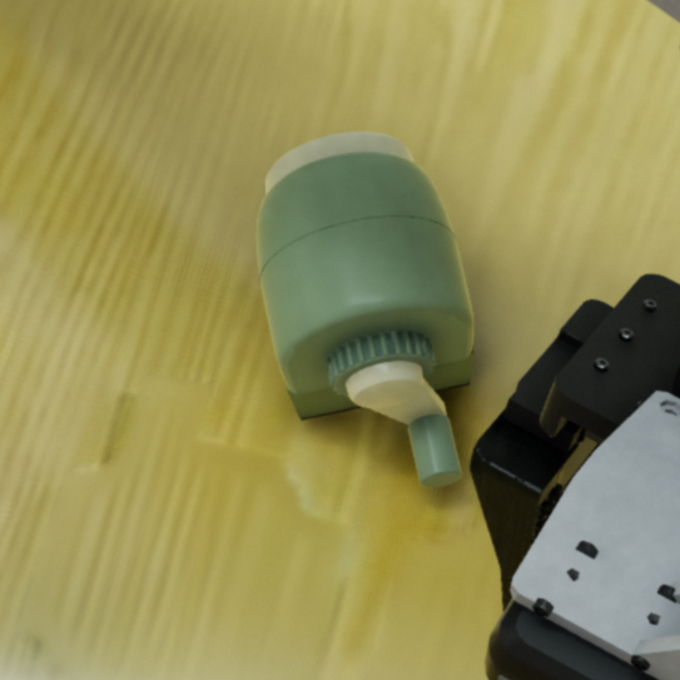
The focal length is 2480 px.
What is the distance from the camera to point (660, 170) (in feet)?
2.75

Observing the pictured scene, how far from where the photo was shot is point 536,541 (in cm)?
54.4

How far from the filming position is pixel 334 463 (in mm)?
806

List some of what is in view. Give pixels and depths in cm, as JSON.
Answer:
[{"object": "green pencil sharpener", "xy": [391, 248], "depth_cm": 74.8}]

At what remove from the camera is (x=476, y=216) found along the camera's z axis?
83.6cm

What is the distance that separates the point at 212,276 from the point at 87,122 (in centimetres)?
7.5

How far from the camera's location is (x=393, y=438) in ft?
2.65

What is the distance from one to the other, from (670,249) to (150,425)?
0.18 m

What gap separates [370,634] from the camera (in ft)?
2.57

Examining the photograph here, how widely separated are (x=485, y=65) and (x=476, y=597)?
191 mm

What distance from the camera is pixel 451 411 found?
810mm

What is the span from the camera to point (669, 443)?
22.19 inches

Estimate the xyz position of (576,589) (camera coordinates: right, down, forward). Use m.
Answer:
(0.051, 0.054, 0.539)

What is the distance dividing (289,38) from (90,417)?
6.06 inches

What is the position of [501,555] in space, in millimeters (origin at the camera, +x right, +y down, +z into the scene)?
(41, 55, 629)
